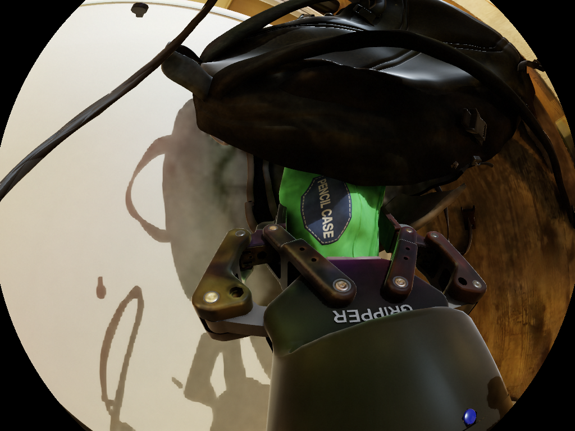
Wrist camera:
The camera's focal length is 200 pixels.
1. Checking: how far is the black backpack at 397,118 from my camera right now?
0.122 meters.
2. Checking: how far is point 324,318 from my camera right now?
0.065 meters.
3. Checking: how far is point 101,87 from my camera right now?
0.156 meters.
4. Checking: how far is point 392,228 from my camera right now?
0.128 meters.
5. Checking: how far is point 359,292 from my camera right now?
0.076 meters.
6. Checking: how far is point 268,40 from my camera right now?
0.173 meters.
